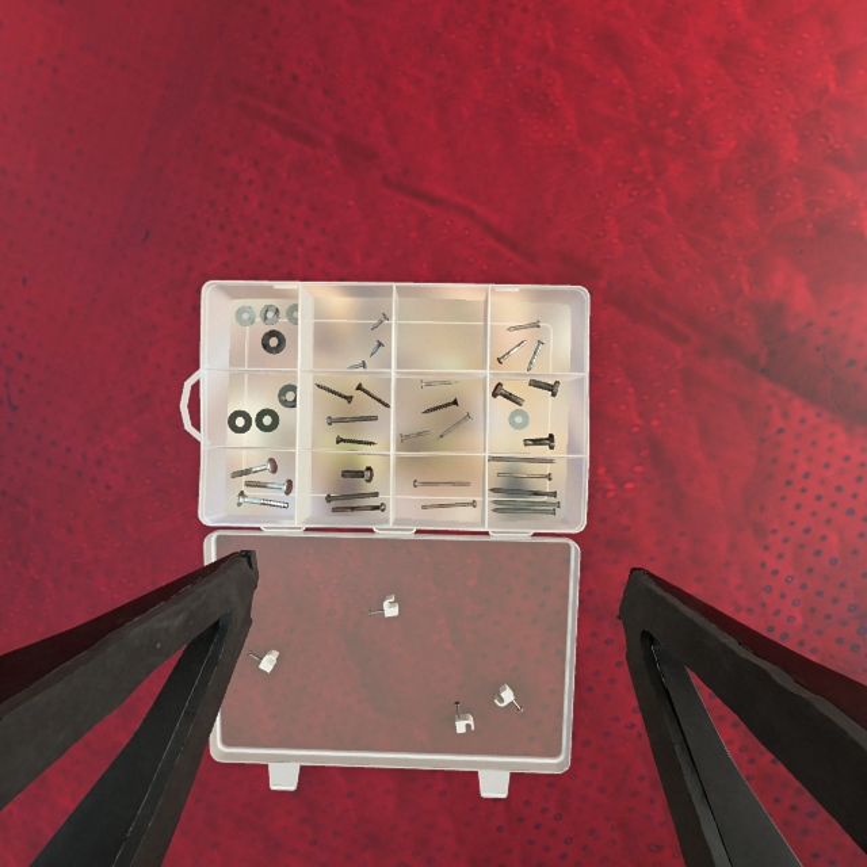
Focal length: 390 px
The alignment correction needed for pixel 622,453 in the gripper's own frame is 4.8 inches right and 1.9 inches down.
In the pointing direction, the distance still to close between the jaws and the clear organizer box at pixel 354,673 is 3.8 inches.
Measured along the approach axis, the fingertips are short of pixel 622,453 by 6.5 inches.
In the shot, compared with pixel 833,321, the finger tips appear lower.
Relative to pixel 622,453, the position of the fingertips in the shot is lower.
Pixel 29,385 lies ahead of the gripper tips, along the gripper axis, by 7.0 inches.
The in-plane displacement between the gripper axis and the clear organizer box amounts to 2.3 inches left and 7.2 inches down.
